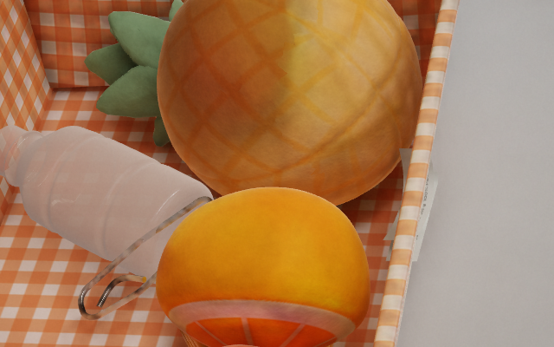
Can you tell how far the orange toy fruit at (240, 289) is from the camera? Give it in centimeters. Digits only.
58.3
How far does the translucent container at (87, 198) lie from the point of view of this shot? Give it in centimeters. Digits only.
68.2
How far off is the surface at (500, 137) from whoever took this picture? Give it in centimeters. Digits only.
73.1
